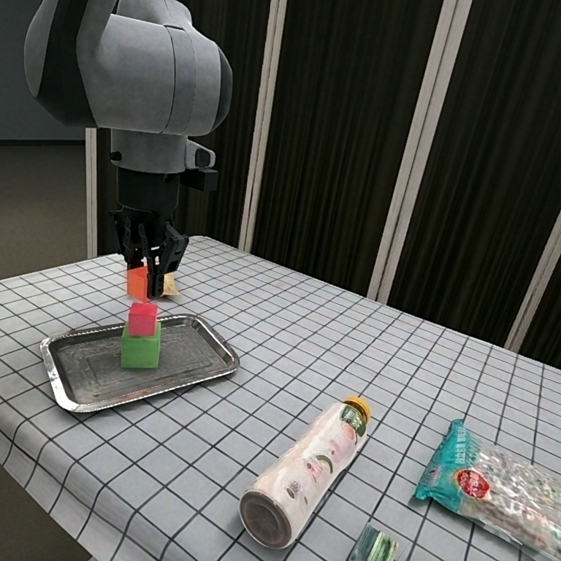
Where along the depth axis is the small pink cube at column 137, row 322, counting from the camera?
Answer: 60 centimeters
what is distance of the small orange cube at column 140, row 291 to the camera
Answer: 58 centimeters
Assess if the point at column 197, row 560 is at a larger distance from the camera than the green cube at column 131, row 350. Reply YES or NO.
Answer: NO
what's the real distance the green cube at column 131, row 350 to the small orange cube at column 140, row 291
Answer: 9 centimeters
